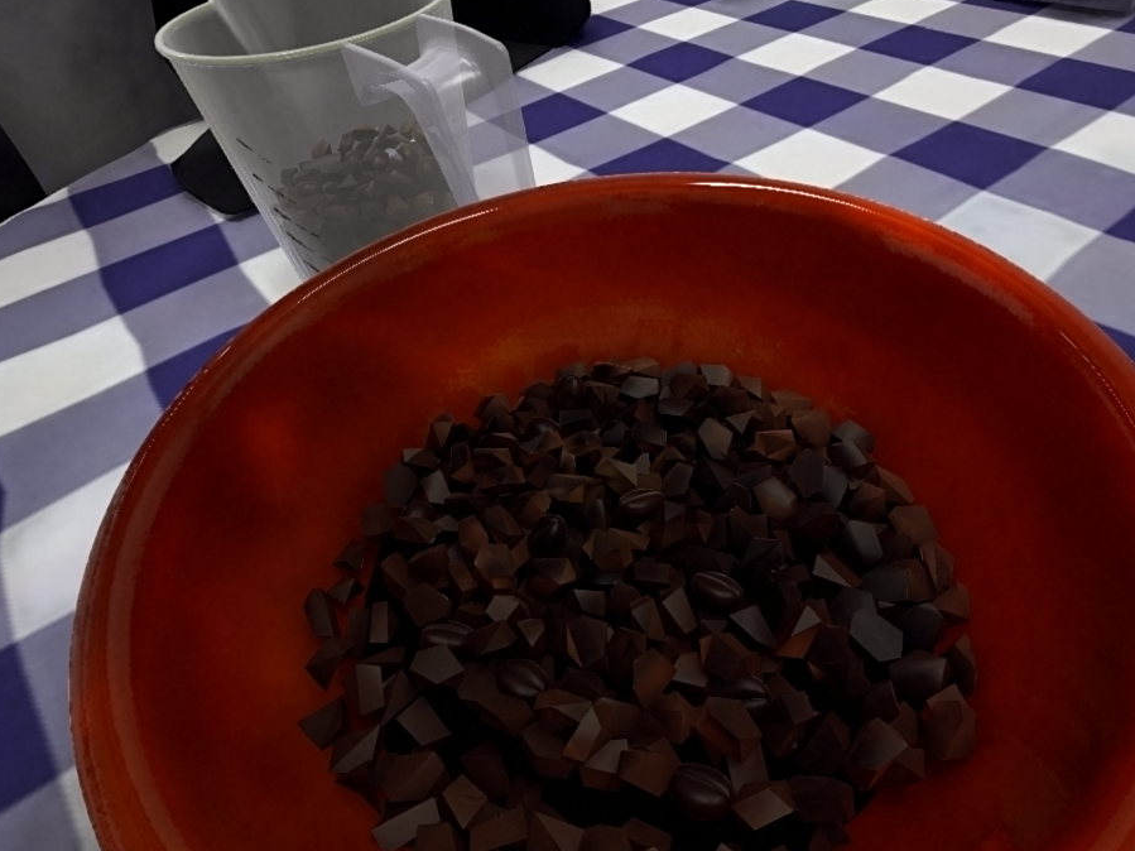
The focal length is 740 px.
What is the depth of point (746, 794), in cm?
10.6
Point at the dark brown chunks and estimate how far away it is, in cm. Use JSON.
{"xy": [653, 662], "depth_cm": 11.9}
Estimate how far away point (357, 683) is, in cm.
12.3
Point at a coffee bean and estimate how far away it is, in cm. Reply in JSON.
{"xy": [705, 784], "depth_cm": 10.7}
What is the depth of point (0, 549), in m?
0.185
